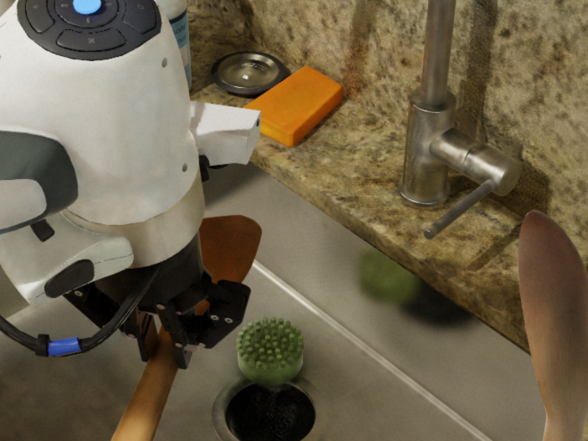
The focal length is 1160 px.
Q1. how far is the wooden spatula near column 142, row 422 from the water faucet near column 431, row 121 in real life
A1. Around 14.9 inches.

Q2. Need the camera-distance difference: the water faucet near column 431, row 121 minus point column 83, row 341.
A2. Around 13.1 inches.

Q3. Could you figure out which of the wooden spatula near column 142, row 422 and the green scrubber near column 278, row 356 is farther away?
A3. The green scrubber.

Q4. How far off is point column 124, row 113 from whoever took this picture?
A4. Around 23.1 inches.

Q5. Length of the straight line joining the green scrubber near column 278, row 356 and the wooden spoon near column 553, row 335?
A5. Around 24.5 inches.

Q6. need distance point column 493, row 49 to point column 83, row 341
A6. Around 19.6 inches.

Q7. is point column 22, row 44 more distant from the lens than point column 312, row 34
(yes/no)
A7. No.

